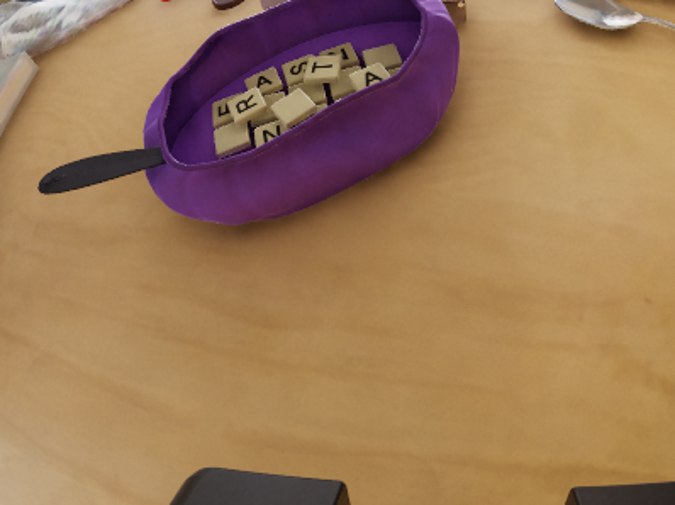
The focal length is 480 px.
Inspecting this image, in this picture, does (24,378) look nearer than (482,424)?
No

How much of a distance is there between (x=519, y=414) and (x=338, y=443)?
8.0cm

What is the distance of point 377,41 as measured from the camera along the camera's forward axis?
25.9 centimetres

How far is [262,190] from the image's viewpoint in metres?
0.224

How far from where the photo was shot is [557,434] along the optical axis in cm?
17.5

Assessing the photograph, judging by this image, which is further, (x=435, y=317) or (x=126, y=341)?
(x=126, y=341)

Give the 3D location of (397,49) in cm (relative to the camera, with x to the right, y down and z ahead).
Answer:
(3.0, -11.5, 25.3)

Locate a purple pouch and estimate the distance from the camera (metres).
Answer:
[360,136], 0.229 metres

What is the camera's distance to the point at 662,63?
0.244 meters

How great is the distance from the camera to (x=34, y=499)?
218mm

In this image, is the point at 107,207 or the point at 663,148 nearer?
the point at 663,148

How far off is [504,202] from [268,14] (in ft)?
0.541

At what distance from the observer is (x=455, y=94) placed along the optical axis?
260 millimetres

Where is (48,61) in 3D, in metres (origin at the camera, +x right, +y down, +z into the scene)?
(-0.293, -0.197, 0.397)

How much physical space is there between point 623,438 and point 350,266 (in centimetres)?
14.9

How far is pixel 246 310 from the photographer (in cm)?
23.1

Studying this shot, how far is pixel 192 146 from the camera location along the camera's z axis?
0.255 meters

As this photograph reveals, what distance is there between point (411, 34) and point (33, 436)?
0.322m
